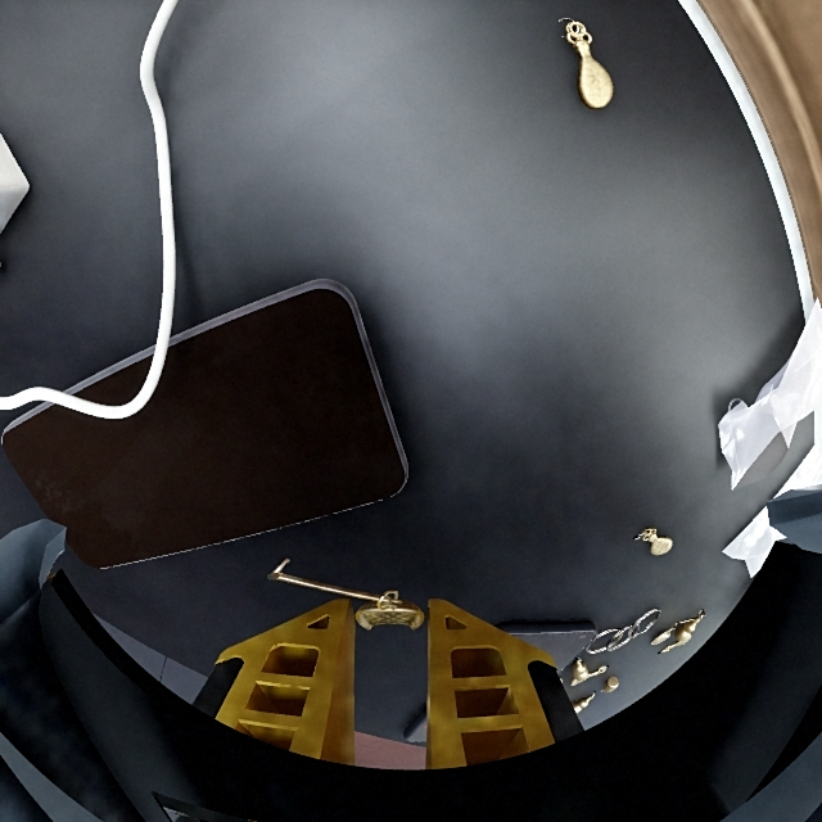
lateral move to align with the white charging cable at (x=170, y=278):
Left 5.8 cm
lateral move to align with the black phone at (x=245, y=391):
Left 4.3 cm
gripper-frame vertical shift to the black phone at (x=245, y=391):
Up 4.2 cm
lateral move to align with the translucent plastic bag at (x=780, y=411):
Right 16.2 cm
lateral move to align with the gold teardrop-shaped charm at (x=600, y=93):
Right 6.3 cm
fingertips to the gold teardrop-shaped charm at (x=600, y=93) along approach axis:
6.9 cm
